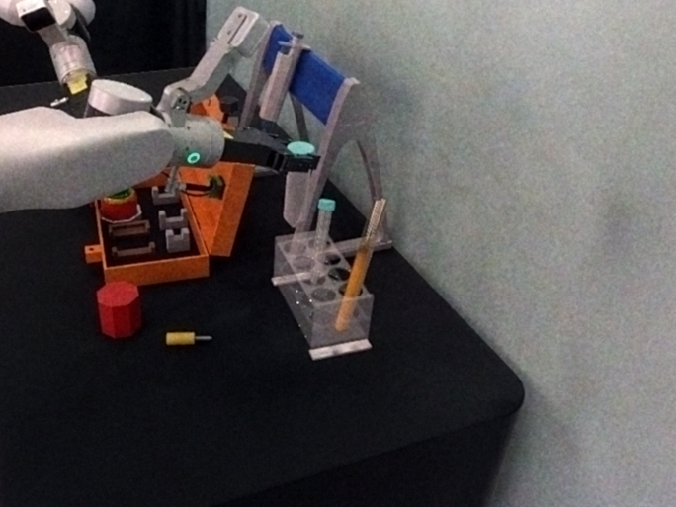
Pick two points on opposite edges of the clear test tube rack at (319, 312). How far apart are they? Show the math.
True size ≈ 18.1 cm
Edge pixels: (294, 234), (355, 351)
Size in the image = √((355 − 294)² + (351 − 234)²) = 132 px
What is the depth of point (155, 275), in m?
0.96
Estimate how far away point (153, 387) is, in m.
0.80
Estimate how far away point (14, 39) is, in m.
1.77
